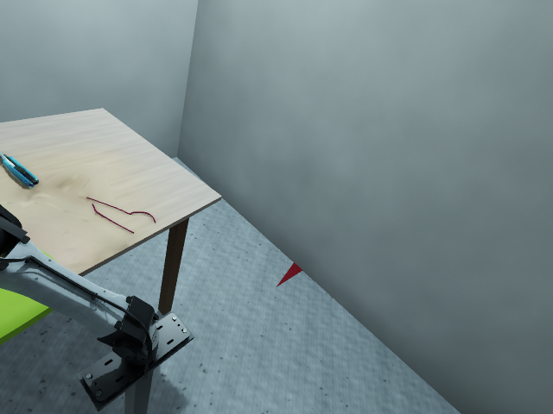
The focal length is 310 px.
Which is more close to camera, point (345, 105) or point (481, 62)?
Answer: point (481, 62)
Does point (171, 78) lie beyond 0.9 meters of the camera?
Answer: yes
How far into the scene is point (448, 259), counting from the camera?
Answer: approx. 1.39 meters
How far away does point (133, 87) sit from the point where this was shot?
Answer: approx. 1.84 meters
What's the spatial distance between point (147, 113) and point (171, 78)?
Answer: approx. 0.28 meters
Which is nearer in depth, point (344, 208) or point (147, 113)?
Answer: point (344, 208)
